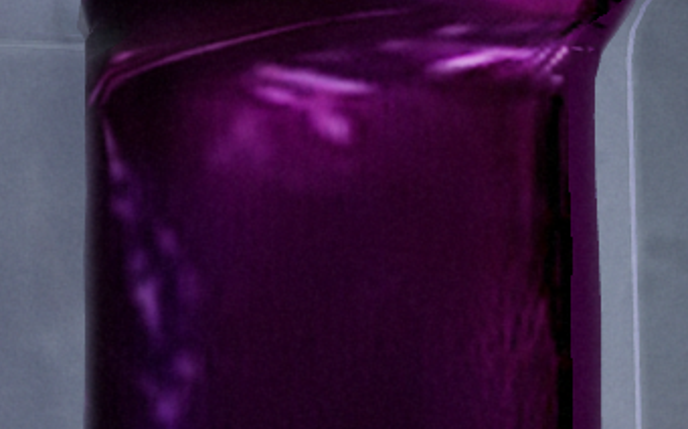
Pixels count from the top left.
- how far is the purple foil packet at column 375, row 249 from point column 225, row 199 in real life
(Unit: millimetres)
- 14 millimetres
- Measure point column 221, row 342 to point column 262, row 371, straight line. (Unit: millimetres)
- 4 millimetres
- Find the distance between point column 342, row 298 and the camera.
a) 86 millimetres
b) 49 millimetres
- a
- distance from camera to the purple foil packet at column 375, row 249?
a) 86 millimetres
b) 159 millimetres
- a
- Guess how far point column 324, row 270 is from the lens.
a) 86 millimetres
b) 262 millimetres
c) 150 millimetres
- a
